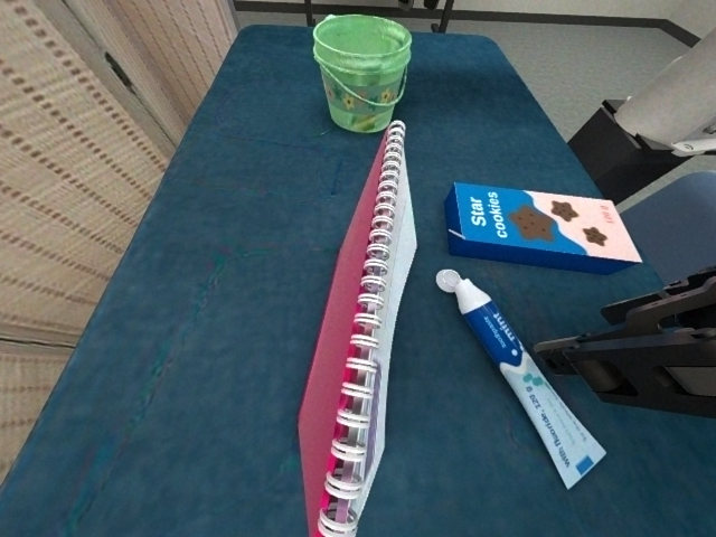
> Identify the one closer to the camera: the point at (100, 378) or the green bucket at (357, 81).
point at (100, 378)
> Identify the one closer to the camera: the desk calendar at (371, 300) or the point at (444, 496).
desk calendar at (371, 300)
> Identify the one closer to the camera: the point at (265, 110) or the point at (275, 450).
point at (275, 450)
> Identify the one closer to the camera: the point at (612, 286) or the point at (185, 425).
point at (185, 425)
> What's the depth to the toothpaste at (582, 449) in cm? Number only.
19.9
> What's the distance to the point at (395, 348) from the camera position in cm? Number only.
23.7
